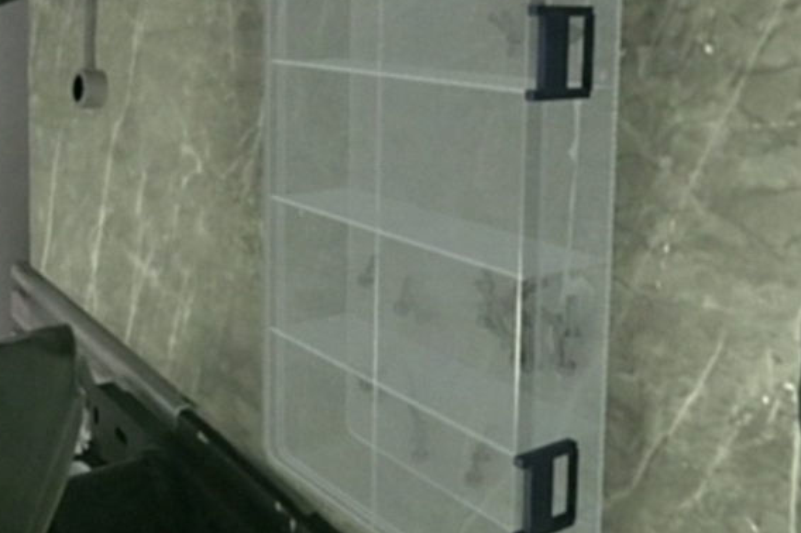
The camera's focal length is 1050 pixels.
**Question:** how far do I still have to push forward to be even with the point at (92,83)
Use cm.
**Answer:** 26.3

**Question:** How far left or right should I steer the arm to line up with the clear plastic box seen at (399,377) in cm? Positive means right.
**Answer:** -1.4

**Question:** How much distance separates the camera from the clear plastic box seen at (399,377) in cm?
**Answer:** 31.1

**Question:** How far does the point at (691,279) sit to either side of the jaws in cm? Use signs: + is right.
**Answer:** 6.3

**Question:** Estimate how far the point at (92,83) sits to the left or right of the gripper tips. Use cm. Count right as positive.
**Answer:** -14.2

